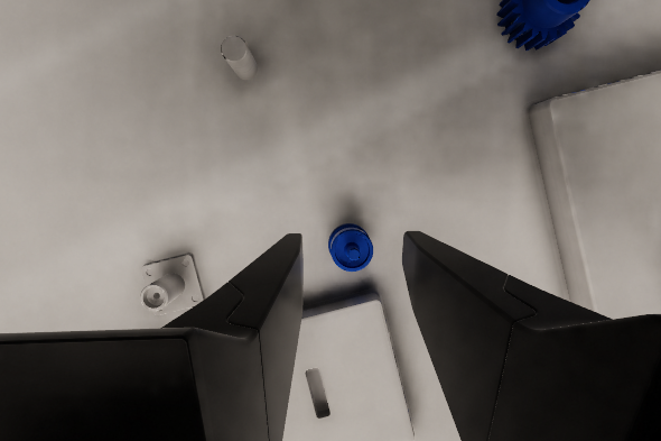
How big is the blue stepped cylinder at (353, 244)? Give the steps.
True span ≈ 1.3 cm
Opposite edges: (331, 256), (369, 237)
Apparent span = √((369 − 331)² + (256 − 237)²) = 42 px
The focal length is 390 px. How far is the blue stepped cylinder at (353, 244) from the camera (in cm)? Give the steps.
Distance from the camera = focal length × true span / apparent span = 390 × 1.3 / 42 = 12.1 cm
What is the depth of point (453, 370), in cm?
7.9
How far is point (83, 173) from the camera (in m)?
0.132
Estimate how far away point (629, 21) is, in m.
0.133
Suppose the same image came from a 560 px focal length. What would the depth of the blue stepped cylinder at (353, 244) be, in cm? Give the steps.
Distance from the camera = focal length × true span / apparent span = 560 × 1.3 / 42 = 17.3 cm
